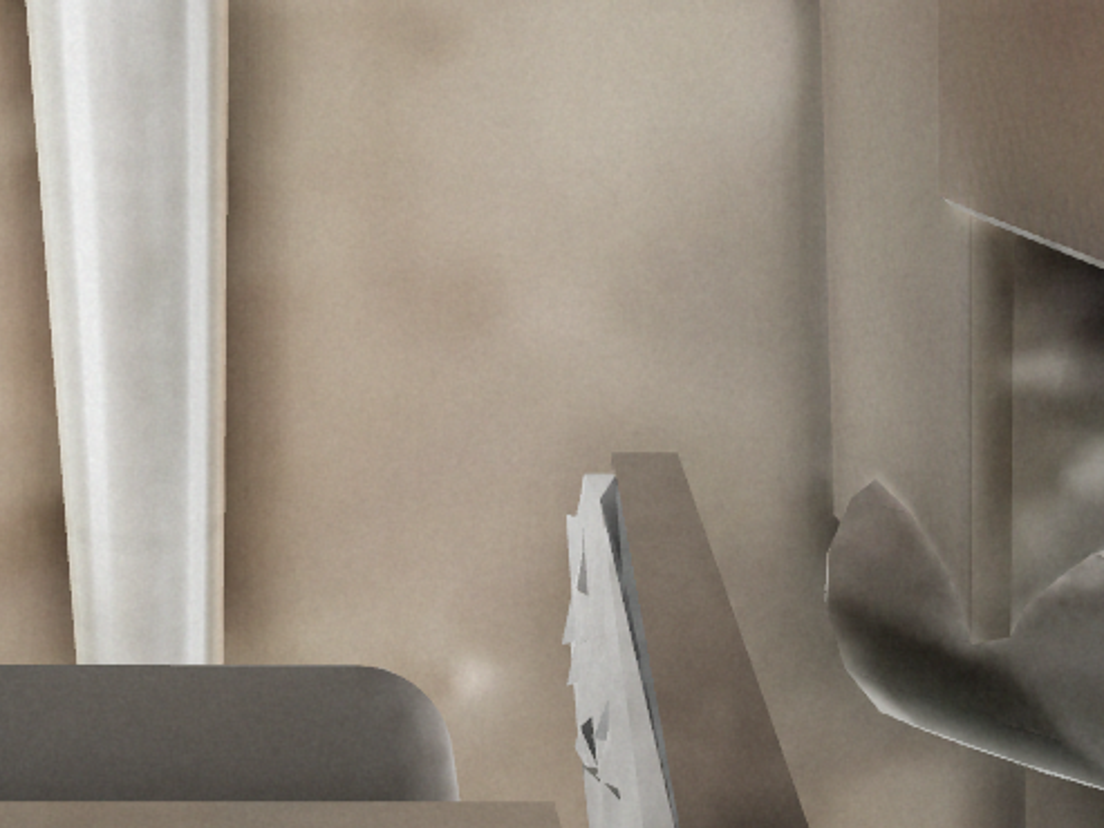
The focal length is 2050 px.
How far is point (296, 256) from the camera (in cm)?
15.9
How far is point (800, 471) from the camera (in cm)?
17.8
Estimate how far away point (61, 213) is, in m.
0.14
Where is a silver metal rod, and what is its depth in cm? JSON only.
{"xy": [122, 274], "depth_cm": 14.2}
